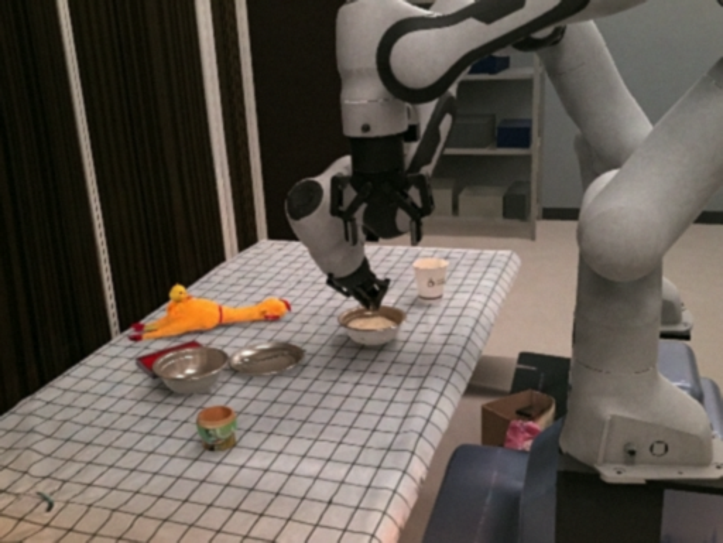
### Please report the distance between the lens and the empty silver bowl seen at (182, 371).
1.42 meters.

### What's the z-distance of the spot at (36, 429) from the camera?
1.26 meters.

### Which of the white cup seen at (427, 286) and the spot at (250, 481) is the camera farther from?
The white cup seen at (427, 286).

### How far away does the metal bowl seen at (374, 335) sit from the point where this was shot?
1.48 meters.

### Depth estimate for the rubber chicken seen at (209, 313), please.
1.60 meters.

